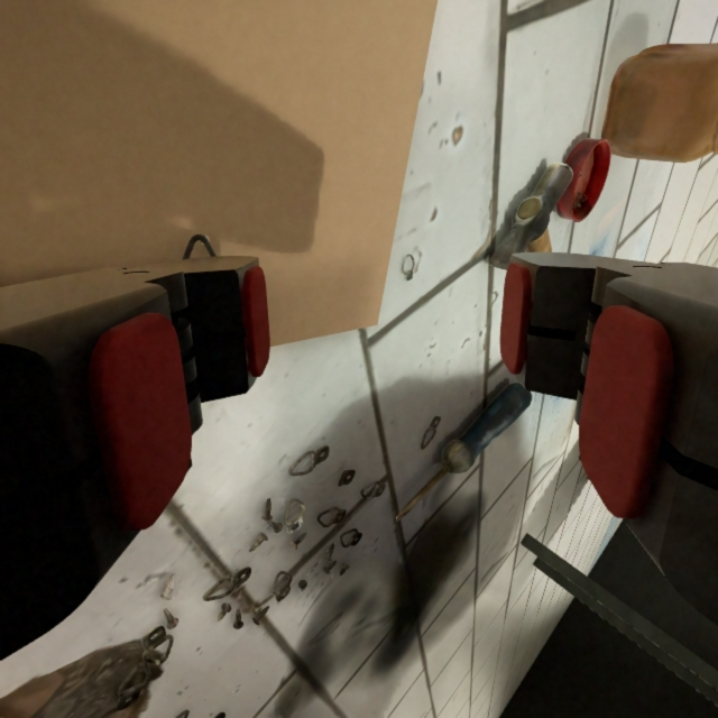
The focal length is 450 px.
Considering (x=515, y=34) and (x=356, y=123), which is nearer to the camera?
(x=356, y=123)

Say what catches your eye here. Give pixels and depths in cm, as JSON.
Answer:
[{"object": "metal hanger", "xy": [238, 579], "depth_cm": 26.7}, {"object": "dark blue screwdriver", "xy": [513, 395], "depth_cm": 42.9}, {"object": "hammer", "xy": [533, 223], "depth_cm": 31.2}, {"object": "dark stool", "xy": [700, 670], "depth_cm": 65.2}]

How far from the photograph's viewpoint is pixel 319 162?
188mm

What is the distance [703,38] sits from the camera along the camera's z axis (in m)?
0.454

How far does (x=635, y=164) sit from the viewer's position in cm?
46.1

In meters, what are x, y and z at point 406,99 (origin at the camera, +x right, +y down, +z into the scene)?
(0.022, -0.120, 0.207)

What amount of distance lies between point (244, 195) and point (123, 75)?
51 millimetres

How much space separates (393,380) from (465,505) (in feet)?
0.925

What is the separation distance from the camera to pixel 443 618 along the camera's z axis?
65.9 cm

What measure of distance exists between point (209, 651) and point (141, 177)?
277 millimetres

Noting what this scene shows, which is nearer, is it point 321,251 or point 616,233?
point 321,251

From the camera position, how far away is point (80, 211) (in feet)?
0.444

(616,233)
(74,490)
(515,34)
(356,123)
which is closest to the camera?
(74,490)

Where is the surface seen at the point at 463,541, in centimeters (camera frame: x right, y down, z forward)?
(13.4, 23.2, 57.2)

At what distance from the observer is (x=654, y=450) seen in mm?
67

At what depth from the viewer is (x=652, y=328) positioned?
0.067 metres

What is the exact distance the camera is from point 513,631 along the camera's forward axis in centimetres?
127.3

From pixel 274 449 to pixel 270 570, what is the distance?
0.099 m
